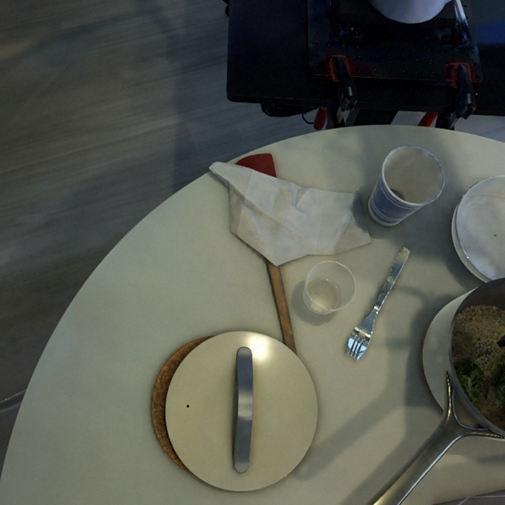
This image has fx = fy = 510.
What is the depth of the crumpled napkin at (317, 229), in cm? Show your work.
Physical size ≈ 21.8 cm
Opposite edges: (228, 208), (368, 242)
Size in pixels = √((368 − 228)² + (242 − 208)²) = 144 px
Depth = focal length × physical size ÷ size in pixels = 510 × 21.8 ÷ 144 = 77.2 cm
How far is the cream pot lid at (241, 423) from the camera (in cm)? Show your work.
Physical size ≈ 20.3 cm
Opposite edges: (241, 330), (241, 491)
Size in pixels = 491 − 330 = 161 px
Depth = focal length × physical size ÷ size in pixels = 510 × 20.3 ÷ 161 = 64.3 cm
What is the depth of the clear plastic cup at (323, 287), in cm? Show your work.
Physical size ≈ 7.5 cm
Opposite edges: (303, 294), (354, 277)
Size in pixels = √((354 − 303)² + (294 − 277)²) = 54 px
Depth = focal length × physical size ÷ size in pixels = 510 × 7.5 ÷ 54 = 70.8 cm
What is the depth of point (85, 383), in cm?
68.8
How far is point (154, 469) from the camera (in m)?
0.66
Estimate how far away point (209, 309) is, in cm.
73.1
